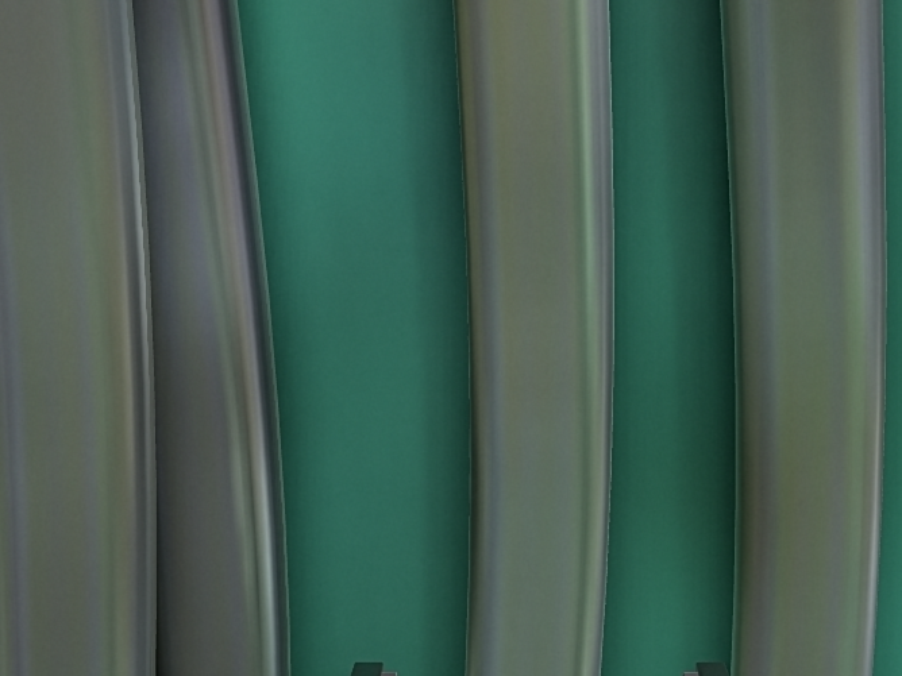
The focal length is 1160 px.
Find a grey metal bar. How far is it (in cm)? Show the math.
Location: (554, 257)
Edge pixels: (466, 273), (614, 270)
Apparent size = √((614 - 466)² + (273 - 270)²) = 148 px
Real size ≈ 2.8 cm
Depth = focal length × real size / apparent size = 1160 × 2.8 / 148 = 21.9 cm
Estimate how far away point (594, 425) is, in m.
0.22
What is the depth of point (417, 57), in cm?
22.3
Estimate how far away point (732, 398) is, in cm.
23.8
